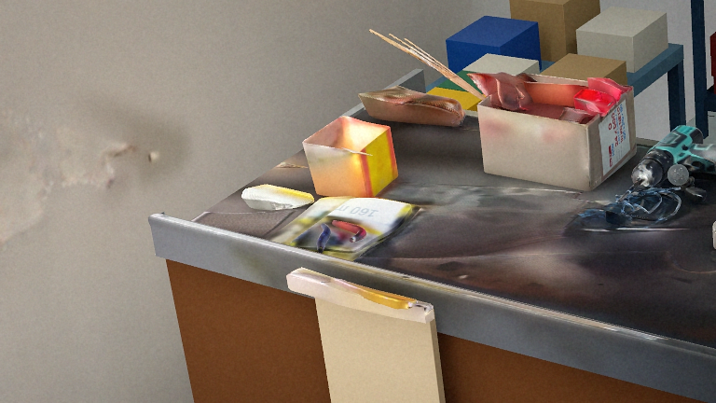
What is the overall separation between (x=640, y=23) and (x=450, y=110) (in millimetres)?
1165

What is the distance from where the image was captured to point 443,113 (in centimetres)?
281.7

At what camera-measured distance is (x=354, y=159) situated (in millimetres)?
2568

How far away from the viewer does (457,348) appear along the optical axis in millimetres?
2278

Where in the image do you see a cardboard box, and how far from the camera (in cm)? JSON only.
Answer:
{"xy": [559, 165], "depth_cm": 254.5}

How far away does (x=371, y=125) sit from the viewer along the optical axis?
2.654 m

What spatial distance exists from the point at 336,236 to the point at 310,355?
0.185 metres

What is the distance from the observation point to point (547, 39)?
12.830 ft

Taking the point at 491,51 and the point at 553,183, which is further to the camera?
the point at 491,51

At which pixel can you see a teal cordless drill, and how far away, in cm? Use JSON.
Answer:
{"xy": [692, 151], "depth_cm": 252.3}

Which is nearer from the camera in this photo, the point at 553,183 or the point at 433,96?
the point at 553,183

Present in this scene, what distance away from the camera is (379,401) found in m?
2.373

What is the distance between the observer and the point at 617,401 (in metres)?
2.138

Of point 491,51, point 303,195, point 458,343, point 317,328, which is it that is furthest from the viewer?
point 491,51

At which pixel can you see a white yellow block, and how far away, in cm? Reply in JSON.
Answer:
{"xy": [276, 201], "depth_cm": 260.5}

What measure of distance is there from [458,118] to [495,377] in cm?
67.6

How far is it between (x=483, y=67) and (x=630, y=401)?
1434mm

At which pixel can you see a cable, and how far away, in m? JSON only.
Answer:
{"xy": [609, 215], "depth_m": 2.423}

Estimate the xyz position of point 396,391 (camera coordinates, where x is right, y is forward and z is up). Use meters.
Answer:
(0.055, 2.341, -0.272)

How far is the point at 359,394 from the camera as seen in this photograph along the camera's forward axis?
2.394 metres

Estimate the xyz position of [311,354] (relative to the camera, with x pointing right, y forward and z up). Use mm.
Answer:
(-70, 2476, -232)
